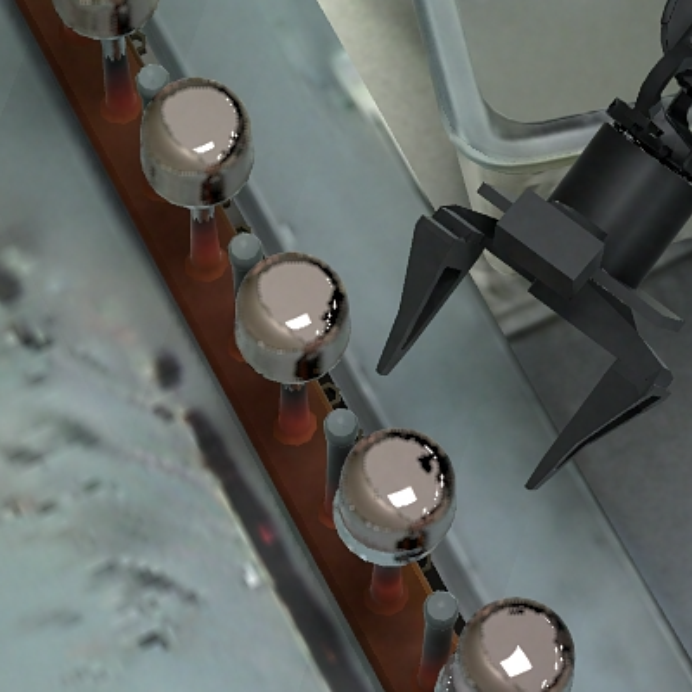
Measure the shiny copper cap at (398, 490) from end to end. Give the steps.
Actual size ≈ 5.8 cm
Edge pixels: (382, 550), (415, 430)
Apparent size = √((415 − 382)² + (550 − 430)²) = 124 px
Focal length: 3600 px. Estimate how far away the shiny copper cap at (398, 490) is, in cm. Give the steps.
Distance = focal length × actual size / apparent size = 3600 × 5.8 / 124 = 168.4 cm
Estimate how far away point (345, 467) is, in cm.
165.8
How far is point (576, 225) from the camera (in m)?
1.549
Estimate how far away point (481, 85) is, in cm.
213.3
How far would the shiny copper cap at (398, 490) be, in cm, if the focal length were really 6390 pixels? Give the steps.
Distance = focal length × actual size / apparent size = 6390 × 5.8 / 124 = 298.9 cm
